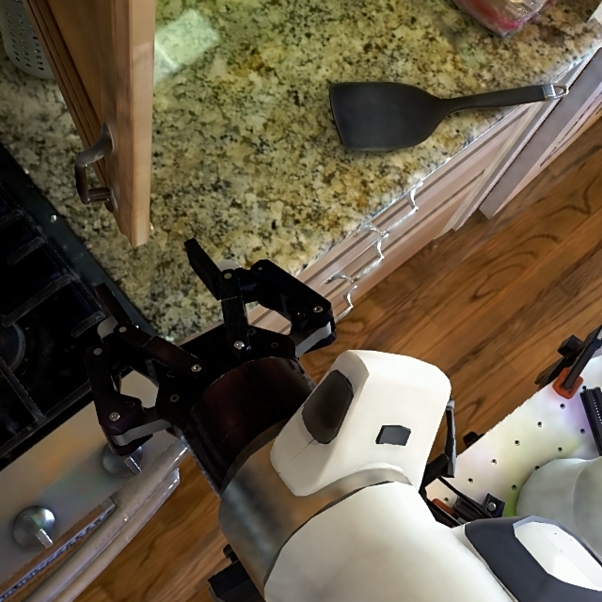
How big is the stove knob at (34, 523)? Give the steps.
Real size ≈ 4.7 cm
Edge pixels: (34, 505), (34, 548)
Size in pixels = 548 - 505 = 43 px
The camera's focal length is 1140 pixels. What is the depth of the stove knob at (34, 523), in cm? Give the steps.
Distance from the camera = focal length * real size / size in pixels = 1140 * 4.7 / 43 = 124.6 cm
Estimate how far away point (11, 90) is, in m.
1.43
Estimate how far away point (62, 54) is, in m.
0.84
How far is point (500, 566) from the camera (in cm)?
50.7
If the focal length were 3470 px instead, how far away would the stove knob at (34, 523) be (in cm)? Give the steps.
Distance from the camera = focal length * real size / size in pixels = 3470 * 4.7 / 43 = 379.3 cm
